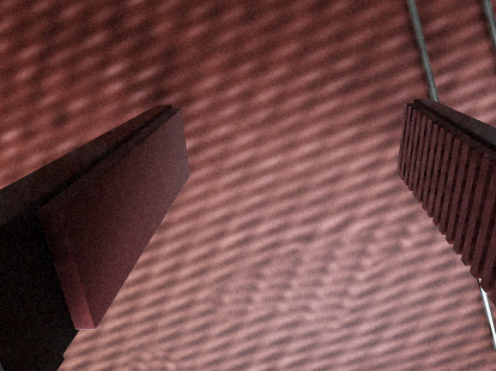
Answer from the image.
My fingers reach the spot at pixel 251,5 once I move 1.4 centimetres left, 3.7 centimetres up and 2.7 centimetres forward.
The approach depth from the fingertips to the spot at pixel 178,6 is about 2.9 centimetres.
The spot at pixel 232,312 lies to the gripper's left.
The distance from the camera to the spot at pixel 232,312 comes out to 16.0 centimetres.
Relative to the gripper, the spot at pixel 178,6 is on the left.
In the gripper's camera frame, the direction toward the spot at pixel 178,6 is up.
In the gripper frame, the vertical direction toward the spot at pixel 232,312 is down.
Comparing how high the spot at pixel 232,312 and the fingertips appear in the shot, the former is lower.
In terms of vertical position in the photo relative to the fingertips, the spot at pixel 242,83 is further up.
